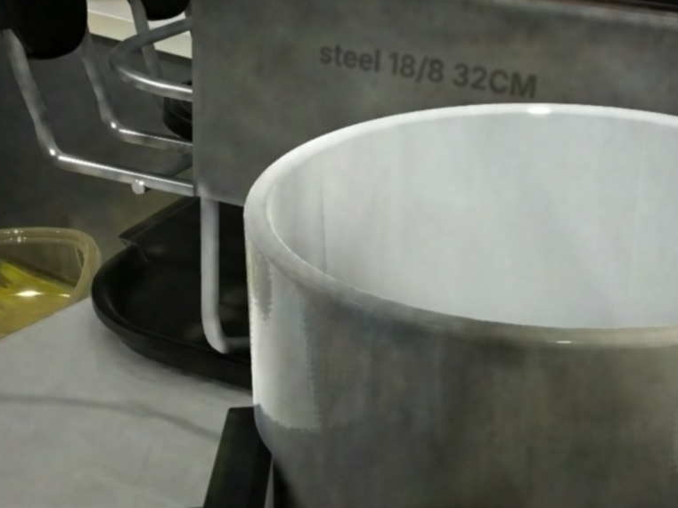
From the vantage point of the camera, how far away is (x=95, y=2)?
0.773m

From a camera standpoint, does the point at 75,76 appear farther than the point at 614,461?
Yes

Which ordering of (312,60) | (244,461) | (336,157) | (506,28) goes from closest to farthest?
(244,461)
(336,157)
(506,28)
(312,60)

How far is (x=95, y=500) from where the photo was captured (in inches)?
10.49

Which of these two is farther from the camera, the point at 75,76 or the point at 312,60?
the point at 75,76

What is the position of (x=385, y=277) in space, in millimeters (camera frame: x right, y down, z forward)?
(8, 4, 180)

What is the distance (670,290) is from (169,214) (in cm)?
27.0

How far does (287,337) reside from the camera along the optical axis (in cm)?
12.5

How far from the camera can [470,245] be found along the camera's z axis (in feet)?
0.604

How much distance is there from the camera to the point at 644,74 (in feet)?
0.704

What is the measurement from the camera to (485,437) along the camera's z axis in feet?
0.363

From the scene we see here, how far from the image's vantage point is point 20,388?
31.1 cm

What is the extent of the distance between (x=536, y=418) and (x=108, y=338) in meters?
0.249

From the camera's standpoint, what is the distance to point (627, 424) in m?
0.108

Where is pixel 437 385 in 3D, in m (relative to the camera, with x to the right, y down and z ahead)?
(0.010, 0.014, 0.111)

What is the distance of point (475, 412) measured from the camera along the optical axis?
4.33 inches

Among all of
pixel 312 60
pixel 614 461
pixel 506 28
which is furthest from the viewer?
pixel 312 60

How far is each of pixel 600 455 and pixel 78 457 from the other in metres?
0.201

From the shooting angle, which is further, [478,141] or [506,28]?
[506,28]

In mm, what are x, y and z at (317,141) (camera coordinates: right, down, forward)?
(-3, -17, 161)

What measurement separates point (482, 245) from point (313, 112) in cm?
8.0

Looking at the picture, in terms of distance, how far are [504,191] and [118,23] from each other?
60.1cm

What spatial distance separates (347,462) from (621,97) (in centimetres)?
12.5
